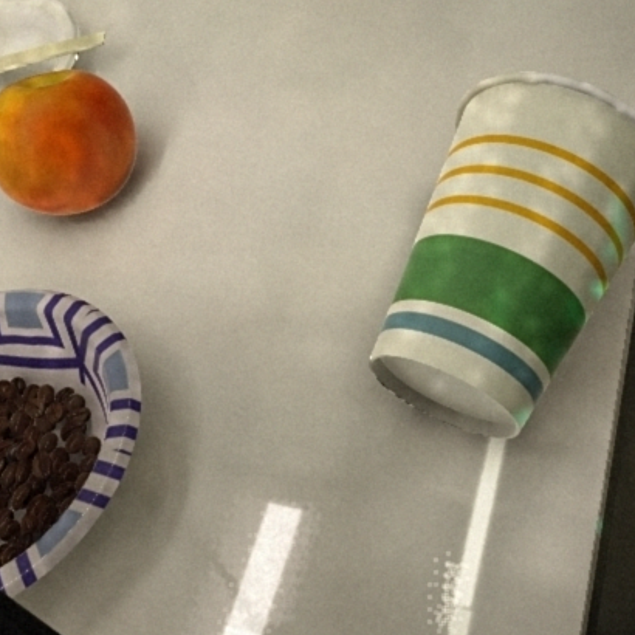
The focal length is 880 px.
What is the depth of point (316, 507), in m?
0.340
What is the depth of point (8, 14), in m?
0.580
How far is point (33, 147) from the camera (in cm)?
42.6
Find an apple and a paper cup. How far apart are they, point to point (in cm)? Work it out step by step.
Apple: at (72, 133), depth: about 42.8 cm
Paper cup: at (496, 234), depth: about 30.1 cm
Offset in the image plane: about 18.8 cm
Depth offset = 42.8 - 30.1 = 12.7 cm
Straight-line distance = sqrt(offset in the image plane^2 + depth offset^2) = sqrt(18.8^2 + 12.7^2) = 22.7 cm
